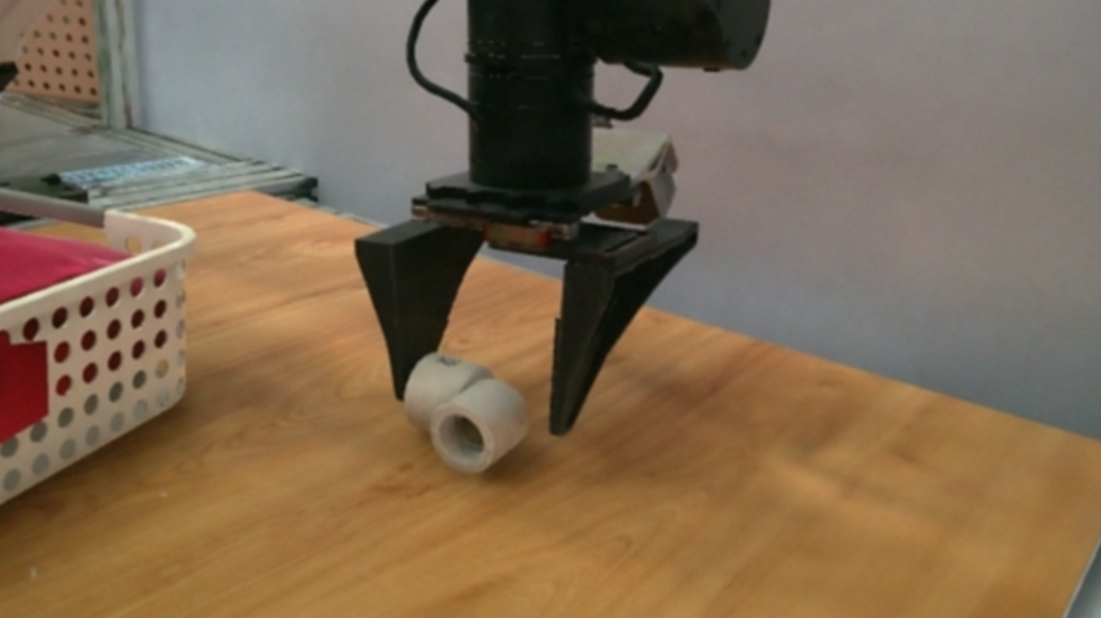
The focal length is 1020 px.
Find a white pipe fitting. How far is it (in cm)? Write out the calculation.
Position in the image: (469, 439)
Edges: (431, 436), (495, 378)
Size in pixels = sqrt((495 - 431)^2 + (436 - 378)^2) = 86 px
Physical size: about 4.0 cm
Distance = focal length * physical size / size in pixels = 1020 * 4.0 / 86 = 47.4 cm
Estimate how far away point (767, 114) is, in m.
0.664
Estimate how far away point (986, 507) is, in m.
0.460
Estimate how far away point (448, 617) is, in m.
0.361
